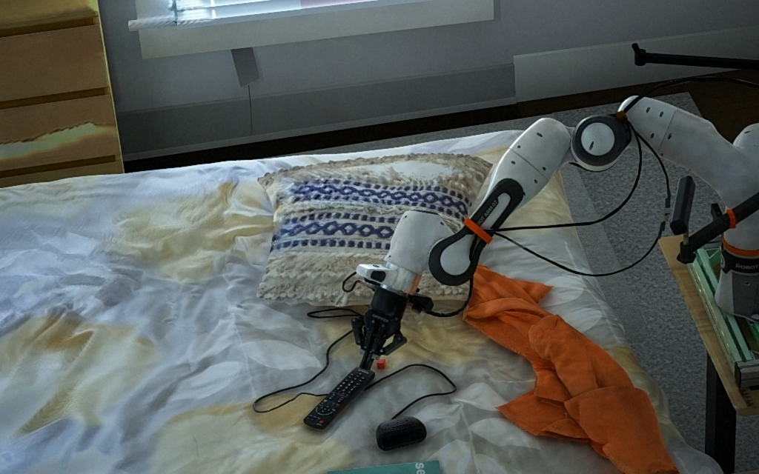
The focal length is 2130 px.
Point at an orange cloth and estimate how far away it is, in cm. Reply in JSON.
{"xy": [622, 432], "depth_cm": 430.9}
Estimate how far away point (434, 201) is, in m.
4.959
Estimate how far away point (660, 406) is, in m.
4.514
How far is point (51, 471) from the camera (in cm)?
441.3
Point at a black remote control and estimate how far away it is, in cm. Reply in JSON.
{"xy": [354, 381], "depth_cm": 459.8}
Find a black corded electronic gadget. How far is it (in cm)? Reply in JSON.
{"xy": [392, 440], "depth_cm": 441.3}
